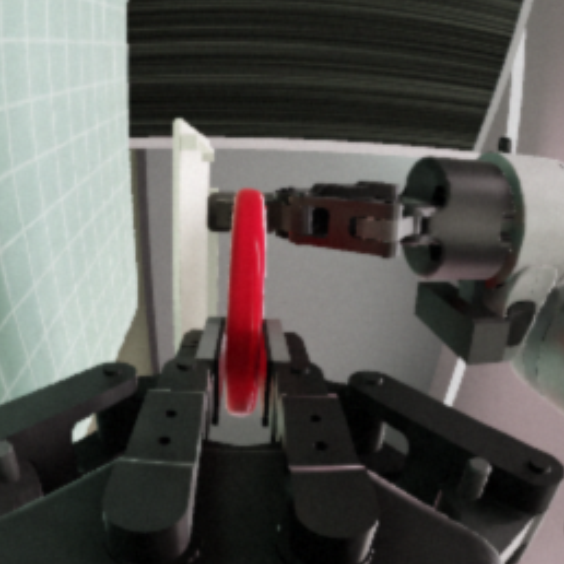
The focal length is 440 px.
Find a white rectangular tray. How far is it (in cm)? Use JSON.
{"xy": [184, 136], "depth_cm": 15.1}
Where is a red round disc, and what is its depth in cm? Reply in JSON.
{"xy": [239, 342], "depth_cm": 14.2}
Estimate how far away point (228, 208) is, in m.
0.238
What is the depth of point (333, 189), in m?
0.232
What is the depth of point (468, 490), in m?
0.066
